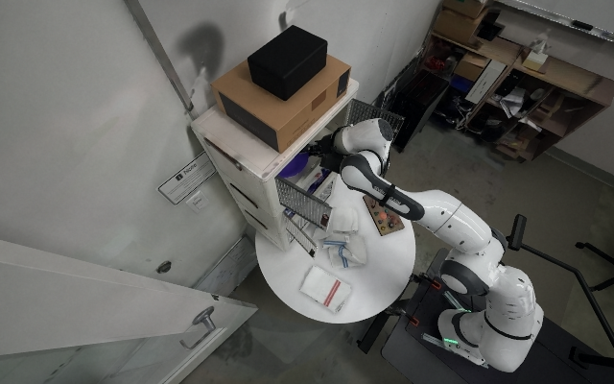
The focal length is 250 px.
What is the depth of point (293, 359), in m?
1.768
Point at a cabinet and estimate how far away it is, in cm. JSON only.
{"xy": [261, 192], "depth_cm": 74.7}
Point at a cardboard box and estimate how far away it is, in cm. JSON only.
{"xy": [289, 122], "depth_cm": 61.3}
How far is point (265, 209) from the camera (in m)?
0.892
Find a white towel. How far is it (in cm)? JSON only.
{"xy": [347, 255], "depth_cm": 128.0}
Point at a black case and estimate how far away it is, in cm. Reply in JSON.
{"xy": [277, 64], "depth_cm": 58.8}
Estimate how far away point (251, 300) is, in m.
1.942
